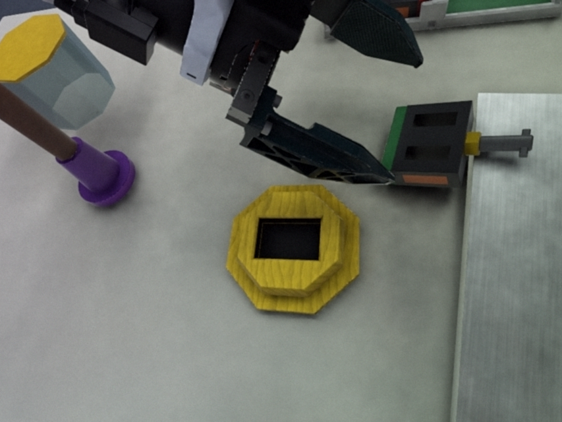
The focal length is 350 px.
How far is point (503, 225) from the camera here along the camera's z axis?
7.09 inches

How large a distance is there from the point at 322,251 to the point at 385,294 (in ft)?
0.13

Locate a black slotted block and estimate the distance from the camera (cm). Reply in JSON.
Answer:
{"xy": [421, 146], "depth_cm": 20.0}

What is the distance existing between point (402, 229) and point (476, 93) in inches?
3.99

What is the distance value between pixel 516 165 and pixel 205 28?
167 mm

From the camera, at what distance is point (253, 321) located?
20.2 centimetres

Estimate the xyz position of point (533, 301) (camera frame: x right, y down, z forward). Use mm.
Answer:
(112, 40, 164)

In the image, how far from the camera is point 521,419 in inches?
5.85

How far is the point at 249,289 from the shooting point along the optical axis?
204 millimetres

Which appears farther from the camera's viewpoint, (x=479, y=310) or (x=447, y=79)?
(x=447, y=79)

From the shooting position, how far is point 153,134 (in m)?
0.28

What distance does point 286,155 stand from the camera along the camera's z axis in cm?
16.1

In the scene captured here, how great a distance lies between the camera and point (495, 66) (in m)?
0.23

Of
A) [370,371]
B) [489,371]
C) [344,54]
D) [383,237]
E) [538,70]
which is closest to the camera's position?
[489,371]

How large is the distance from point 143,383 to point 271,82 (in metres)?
0.22

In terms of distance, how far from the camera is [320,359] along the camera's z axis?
18.6 cm

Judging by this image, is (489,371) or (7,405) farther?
(7,405)

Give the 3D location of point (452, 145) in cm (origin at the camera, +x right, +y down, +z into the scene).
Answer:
(9.0, -3.4, 19.1)
